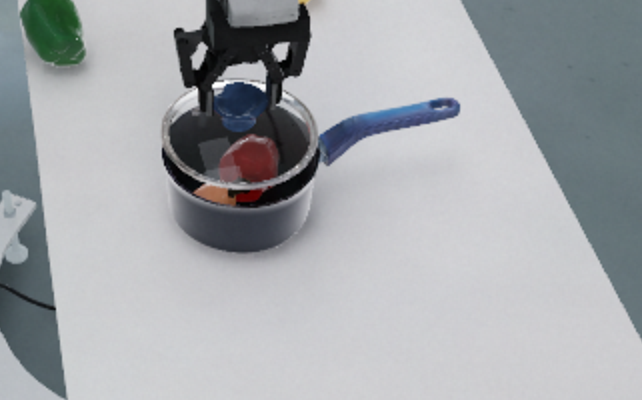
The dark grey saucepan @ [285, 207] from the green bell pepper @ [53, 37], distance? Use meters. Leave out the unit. 0.41
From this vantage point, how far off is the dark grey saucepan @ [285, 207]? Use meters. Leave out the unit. 1.25
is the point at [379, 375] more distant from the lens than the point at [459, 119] Nope
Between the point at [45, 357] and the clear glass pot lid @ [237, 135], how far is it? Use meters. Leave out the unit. 0.99
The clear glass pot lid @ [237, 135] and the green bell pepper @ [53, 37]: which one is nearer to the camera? clear glass pot lid
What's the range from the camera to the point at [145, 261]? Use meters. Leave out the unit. 1.27
